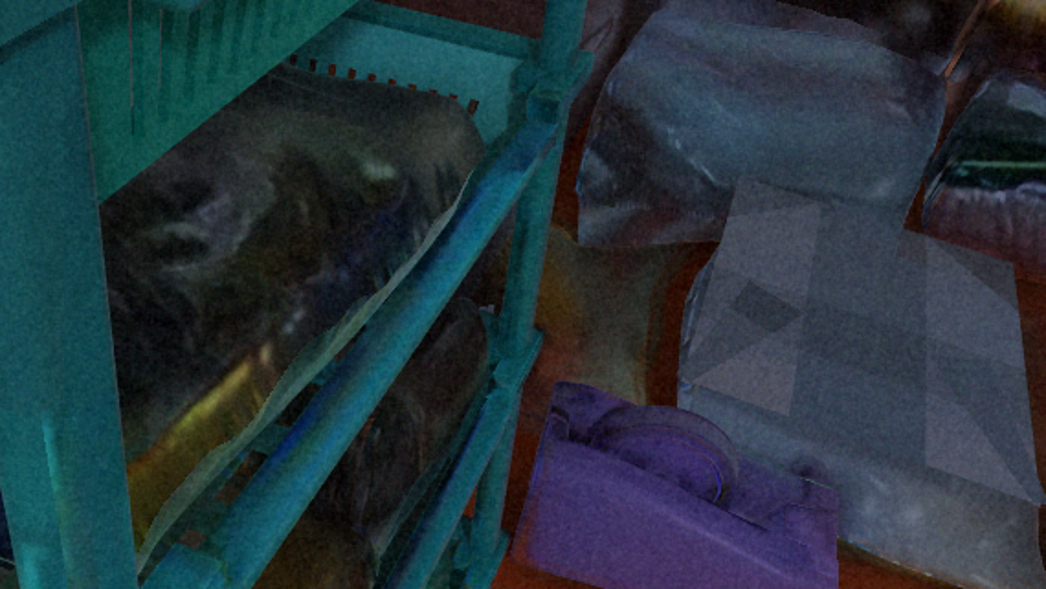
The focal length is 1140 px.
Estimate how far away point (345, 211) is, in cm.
34.2
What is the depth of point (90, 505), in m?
0.173
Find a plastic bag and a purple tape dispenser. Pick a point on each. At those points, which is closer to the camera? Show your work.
Plastic bag: at (936, 356), depth ≈ 77.0 cm
Purple tape dispenser: at (672, 492), depth ≈ 65.0 cm
Comparison: 65.0 < 77.0
Answer: purple tape dispenser
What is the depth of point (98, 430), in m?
0.169
